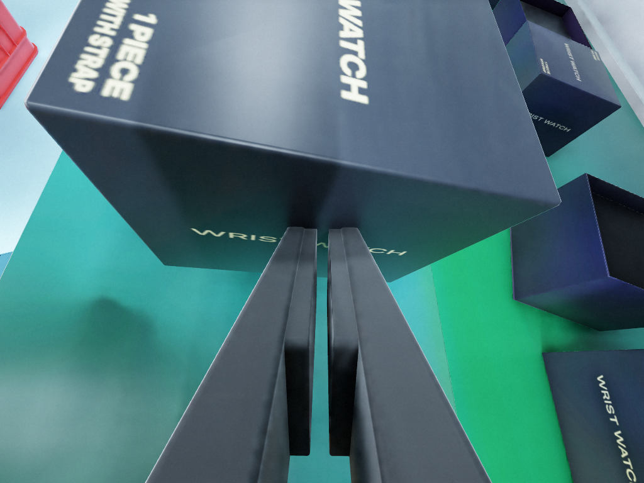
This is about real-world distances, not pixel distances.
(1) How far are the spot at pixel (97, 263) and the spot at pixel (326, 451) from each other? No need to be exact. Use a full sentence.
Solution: The spot at pixel (97, 263) and the spot at pixel (326, 451) are 18cm apart.
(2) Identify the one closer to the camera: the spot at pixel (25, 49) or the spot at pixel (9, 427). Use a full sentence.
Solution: Comparing the spot at pixel (25, 49) with the spot at pixel (9, 427), the nearer to the camera is the spot at pixel (9, 427).
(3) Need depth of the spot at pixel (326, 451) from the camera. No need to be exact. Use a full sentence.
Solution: In camera coordinates, the spot at pixel (326, 451) has a depth of 16cm.
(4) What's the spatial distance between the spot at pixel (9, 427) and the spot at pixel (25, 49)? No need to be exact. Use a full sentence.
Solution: Going straight from the spot at pixel (9, 427) to the spot at pixel (25, 49) covers 156cm.
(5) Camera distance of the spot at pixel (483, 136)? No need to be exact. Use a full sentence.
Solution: The picture puts the spot at pixel (483, 136) at a depth of 6cm.
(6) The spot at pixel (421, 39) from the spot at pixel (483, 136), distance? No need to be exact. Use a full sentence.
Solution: The distance of the spot at pixel (421, 39) from the spot at pixel (483, 136) is about 3cm.
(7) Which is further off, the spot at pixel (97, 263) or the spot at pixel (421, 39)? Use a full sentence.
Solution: In terms of distance to the camera, between the spot at pixel (97, 263) and the spot at pixel (421, 39) the larger belongs to the spot at pixel (97, 263).
